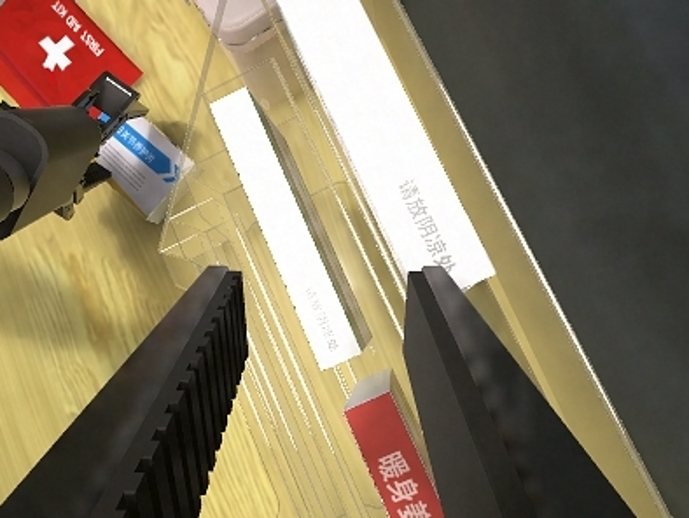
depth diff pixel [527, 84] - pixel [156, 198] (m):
-0.186
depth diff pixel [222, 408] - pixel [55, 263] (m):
-0.427
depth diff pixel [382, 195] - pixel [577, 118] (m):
-0.109
